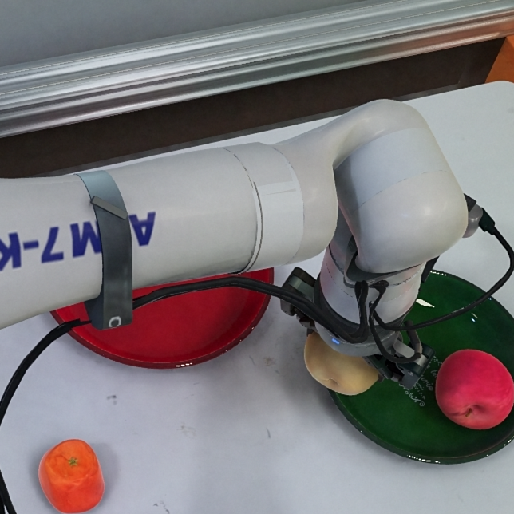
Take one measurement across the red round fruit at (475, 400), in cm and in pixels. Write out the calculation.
Actual size ≈ 7.9 cm
Opposite edges: (475, 349), (475, 429)
Apparent size = 429 - 349 = 80 px
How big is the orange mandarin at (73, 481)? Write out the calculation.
Actual size ≈ 6.8 cm
Opposite edges: (55, 445), (88, 510)
Apparent size = √((88 - 55)² + (510 - 445)²) = 73 px
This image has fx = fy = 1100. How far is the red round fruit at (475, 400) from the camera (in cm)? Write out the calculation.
Distance = focal length · actual size / apparent size = 1100 · 7.9 / 80 = 108.6 cm
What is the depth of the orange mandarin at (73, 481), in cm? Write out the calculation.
Distance = focal length · actual size / apparent size = 1100 · 6.8 / 73 = 102.5 cm
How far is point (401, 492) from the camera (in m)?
1.072
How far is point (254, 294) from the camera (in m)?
1.154
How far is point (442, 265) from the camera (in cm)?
122.1
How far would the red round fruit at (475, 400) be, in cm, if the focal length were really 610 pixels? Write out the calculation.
Distance = focal length · actual size / apparent size = 610 · 7.9 / 80 = 60.2 cm
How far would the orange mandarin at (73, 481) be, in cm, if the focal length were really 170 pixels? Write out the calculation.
Distance = focal length · actual size / apparent size = 170 · 6.8 / 73 = 15.8 cm
